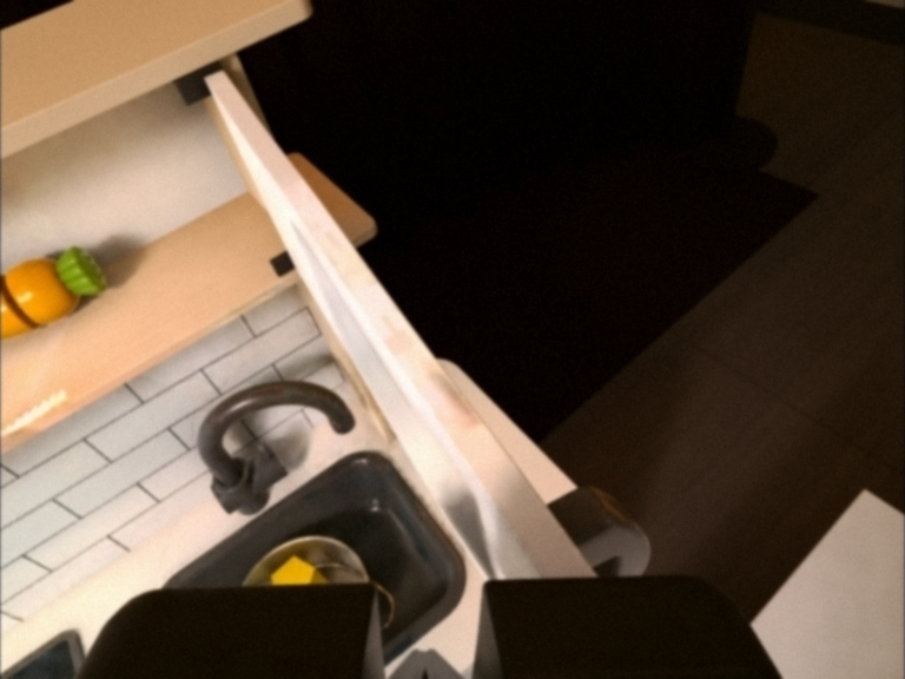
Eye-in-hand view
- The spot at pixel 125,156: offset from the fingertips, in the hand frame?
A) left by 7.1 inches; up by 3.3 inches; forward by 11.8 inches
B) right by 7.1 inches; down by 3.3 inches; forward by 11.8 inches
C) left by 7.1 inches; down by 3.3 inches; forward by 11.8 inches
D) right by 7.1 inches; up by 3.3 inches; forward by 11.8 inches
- A) left by 7.1 inches; up by 3.3 inches; forward by 11.8 inches
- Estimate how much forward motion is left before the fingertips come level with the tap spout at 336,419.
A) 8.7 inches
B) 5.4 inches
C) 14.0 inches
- C) 14.0 inches
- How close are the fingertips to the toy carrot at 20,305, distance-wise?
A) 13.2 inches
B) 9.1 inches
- A) 13.2 inches
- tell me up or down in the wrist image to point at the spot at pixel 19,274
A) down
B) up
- B) up
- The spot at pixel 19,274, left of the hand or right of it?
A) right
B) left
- B) left
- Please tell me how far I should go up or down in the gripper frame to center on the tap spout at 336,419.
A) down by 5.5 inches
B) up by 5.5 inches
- A) down by 5.5 inches
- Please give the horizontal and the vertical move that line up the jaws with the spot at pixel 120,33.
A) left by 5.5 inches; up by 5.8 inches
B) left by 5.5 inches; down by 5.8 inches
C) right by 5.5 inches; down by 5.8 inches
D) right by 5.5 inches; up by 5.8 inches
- A) left by 5.5 inches; up by 5.8 inches
